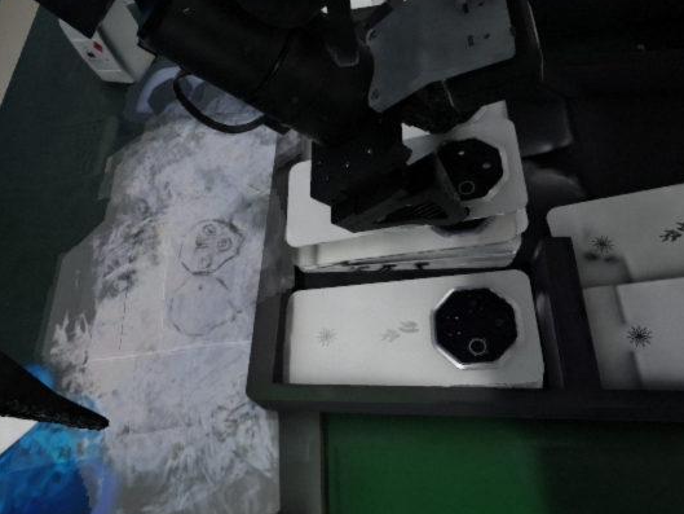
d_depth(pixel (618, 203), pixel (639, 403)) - 8.7 cm
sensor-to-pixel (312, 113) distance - 23.7 cm
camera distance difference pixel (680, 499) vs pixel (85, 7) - 11.1 cm
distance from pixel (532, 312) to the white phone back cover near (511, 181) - 8.6 cm
